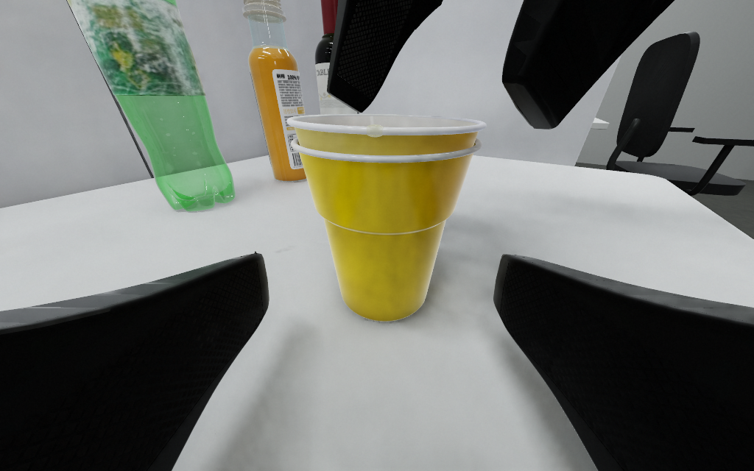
**How far are the gripper fingertips from the green plastic soda bottle at (179, 122)?**
0.222 m

**how much further forward from the fingertips to the surface at (331, 11)**
0.286 m

**how far left-right is the surface at (96, 53) relative to the hand**
Left by 0.198 m

